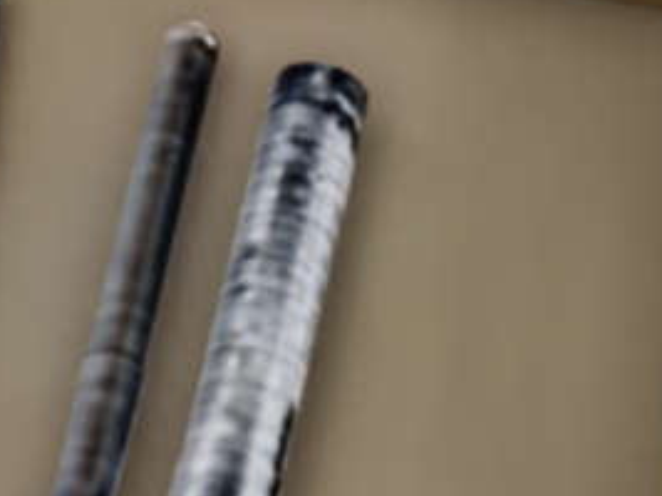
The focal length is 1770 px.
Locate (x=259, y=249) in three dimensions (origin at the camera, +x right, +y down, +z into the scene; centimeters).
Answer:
(-1.4, 0.0, 35.3)

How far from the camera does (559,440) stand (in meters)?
0.353

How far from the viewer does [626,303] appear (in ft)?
1.214

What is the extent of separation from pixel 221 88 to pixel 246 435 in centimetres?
10.0

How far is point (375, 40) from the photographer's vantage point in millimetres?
409

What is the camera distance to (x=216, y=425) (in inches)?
13.08

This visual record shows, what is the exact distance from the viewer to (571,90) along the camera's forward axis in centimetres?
40.1

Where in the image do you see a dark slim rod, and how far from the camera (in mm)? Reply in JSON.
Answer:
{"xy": [154, 231], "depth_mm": 365}

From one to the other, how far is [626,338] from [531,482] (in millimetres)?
39

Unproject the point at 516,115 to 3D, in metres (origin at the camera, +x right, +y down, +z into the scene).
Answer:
(0.041, -0.030, 0.397)

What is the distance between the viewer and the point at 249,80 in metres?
0.402

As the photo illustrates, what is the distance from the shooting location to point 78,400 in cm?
34.5

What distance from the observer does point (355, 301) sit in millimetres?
370
